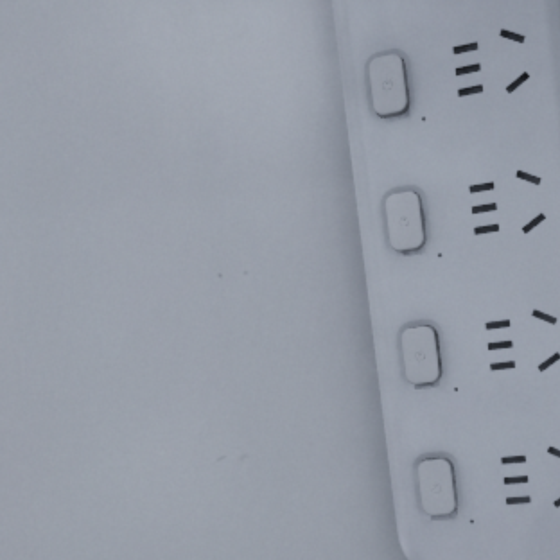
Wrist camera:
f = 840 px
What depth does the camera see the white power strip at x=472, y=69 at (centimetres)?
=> 26.2 cm
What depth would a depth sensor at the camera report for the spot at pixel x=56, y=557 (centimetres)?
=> 34.2 cm
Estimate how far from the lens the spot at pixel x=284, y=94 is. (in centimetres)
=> 31.4 cm
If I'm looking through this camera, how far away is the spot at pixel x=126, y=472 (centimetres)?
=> 33.2 cm
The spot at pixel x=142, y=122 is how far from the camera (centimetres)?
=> 33.6 cm
